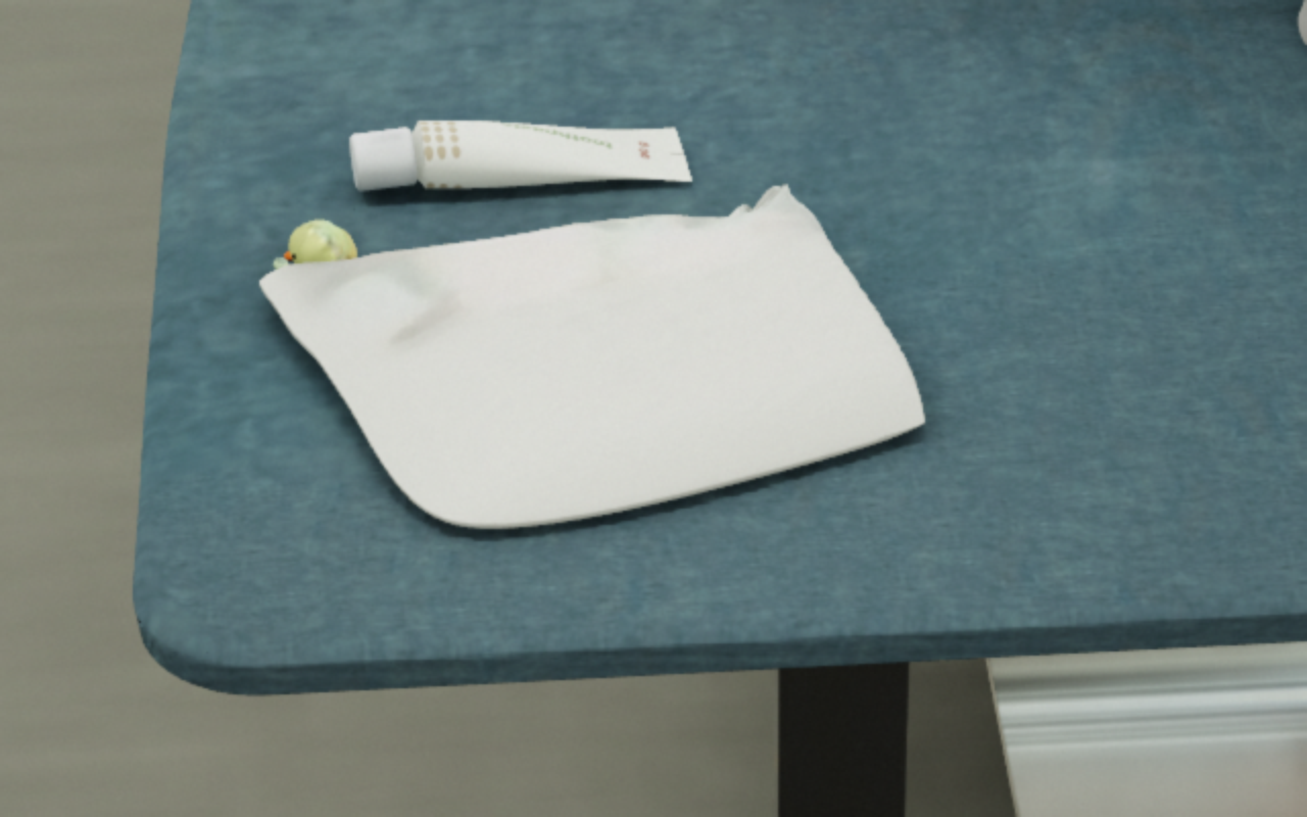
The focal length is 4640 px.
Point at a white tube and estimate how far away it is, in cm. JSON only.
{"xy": [480, 154], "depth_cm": 253.6}
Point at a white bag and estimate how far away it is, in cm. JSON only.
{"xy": [642, 340], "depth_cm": 238.5}
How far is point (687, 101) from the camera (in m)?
2.626
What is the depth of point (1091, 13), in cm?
269.6
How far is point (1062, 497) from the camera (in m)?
2.327
